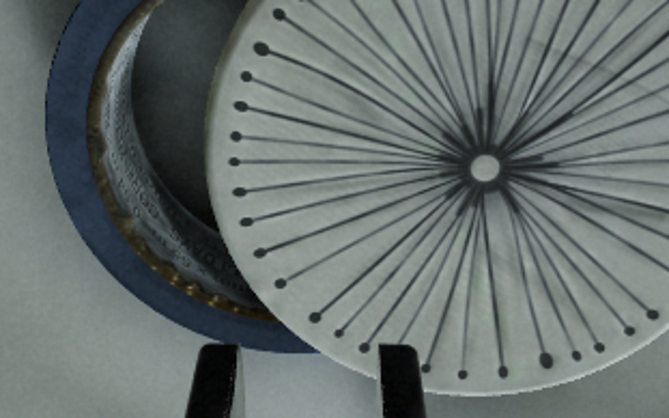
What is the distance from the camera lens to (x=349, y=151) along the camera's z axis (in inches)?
7.39

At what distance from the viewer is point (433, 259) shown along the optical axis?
0.645ft

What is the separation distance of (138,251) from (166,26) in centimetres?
4.8

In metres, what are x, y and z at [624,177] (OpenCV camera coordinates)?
(0.054, -0.006, 0.187)

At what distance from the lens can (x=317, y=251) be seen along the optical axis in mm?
198

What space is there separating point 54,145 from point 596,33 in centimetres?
10.5

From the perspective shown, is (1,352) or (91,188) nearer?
(91,188)

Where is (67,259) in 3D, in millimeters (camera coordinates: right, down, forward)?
(-64, 12, 242)

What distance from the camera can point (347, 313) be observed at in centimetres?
20.3

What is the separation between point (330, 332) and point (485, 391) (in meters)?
0.035

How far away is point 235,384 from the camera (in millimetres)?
160

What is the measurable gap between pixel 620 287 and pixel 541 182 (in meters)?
0.028

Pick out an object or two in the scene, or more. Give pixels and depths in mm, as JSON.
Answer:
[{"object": "blue tape roll", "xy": [87, 61], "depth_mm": 192}]

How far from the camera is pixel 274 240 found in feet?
0.647

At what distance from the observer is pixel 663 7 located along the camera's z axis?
0.565 feet

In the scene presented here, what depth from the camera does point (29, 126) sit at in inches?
8.94

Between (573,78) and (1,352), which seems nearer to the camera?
(573,78)

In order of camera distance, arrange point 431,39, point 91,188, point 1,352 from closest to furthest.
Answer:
point 431,39 < point 91,188 < point 1,352
